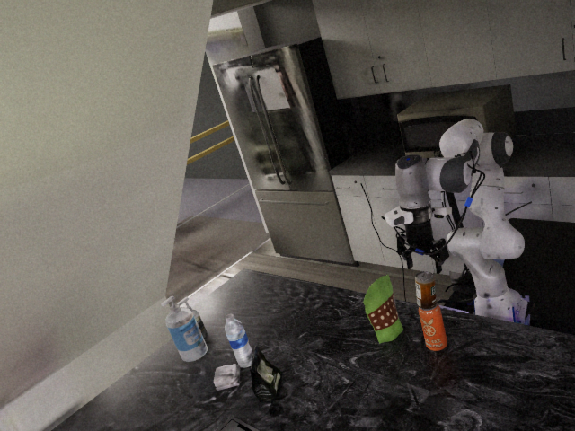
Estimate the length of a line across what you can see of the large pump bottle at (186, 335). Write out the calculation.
Physical size ≈ 26.4 cm
Endpoints: (169, 297), (197, 359)
Size in the image = √((197 - 169)² + (359 - 297)²) = 68 px
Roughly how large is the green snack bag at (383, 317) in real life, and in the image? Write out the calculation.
Physical size ≈ 21.3 cm
Endpoints: (374, 282), (389, 341)
Size in the image = √((389 - 374)² + (341 - 282)²) = 61 px
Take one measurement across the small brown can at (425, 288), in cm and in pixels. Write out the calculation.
Physical size ≈ 11.5 cm
Endpoints: (424, 271), (427, 309)
Size in the image = √((427 - 424)² + (309 - 271)²) = 38 px
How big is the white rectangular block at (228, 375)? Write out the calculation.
Physical size ≈ 9.0 cm
Endpoints: (213, 380), (239, 373)
Size in the image = √((239 - 213)² + (380 - 373)²) = 27 px
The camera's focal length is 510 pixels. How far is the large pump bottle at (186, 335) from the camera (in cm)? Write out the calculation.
Depth = focal length · physical size / size in the image = 510 · 26.4 / 68 = 198.0 cm
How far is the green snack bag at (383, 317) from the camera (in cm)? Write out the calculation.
Depth = focal length · physical size / size in the image = 510 · 21.3 / 61 = 178.1 cm
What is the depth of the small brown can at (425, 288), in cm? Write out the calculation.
Depth = focal length · physical size / size in the image = 510 · 11.5 / 38 = 154.3 cm
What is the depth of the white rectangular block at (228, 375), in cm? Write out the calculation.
Depth = focal length · physical size / size in the image = 510 · 9.0 / 27 = 170.0 cm
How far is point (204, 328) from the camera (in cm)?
206.1
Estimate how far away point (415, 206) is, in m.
1.410
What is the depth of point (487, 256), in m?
1.756
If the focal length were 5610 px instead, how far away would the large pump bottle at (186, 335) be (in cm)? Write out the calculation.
Depth = focal length · physical size / size in the image = 5610 · 26.4 / 68 = 2178.0 cm
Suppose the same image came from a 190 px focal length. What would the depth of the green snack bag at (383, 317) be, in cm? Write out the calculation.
Depth = focal length · physical size / size in the image = 190 · 21.3 / 61 = 66.3 cm
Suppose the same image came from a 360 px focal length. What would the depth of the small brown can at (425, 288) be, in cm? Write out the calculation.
Depth = focal length · physical size / size in the image = 360 · 11.5 / 38 = 108.9 cm
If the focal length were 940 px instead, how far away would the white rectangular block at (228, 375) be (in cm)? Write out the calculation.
Depth = focal length · physical size / size in the image = 940 · 9.0 / 27 = 313.3 cm
